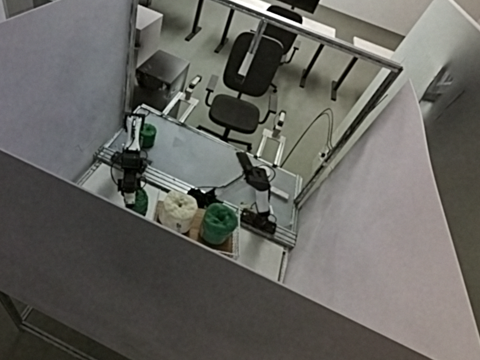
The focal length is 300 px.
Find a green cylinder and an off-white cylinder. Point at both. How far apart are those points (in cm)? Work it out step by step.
Green cylinder: at (213, 224), depth ~ 98.1 cm
Off-white cylinder: at (178, 210), depth ~ 98.8 cm
Offset in the image plane ~ 12.2 cm
Depth offset = 98.8 - 98.1 = 0.7 cm
Total distance = sqrt(offset in the image plane**2 + depth offset**2) = sqrt(12.2**2 + 0.7**2) = 12.2 cm
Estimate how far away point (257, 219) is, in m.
1.61
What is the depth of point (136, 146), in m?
1.25
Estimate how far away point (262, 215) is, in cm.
154.0
